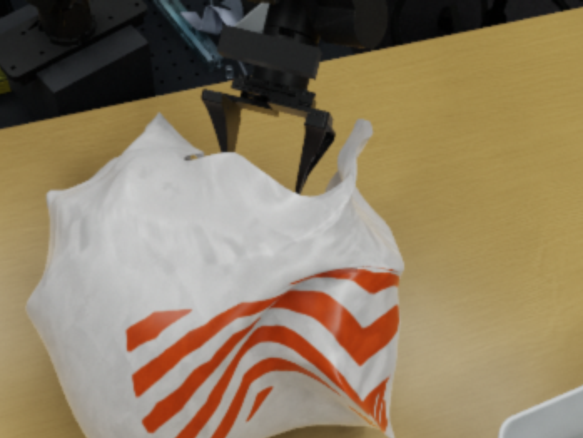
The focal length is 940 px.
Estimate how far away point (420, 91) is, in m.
1.24
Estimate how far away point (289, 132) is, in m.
1.17
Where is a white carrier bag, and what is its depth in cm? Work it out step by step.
Position in the image: (126, 308)
Edge pixels: (33, 291), (399, 303)
Apparent size = sqrt((399 - 33)^2 + (303 - 291)^2) = 366 px
Actual size ≈ 33.7 cm
Depth = focal length * actual size / apparent size = 940 * 33.7 / 366 = 86.6 cm
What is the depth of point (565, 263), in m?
1.14
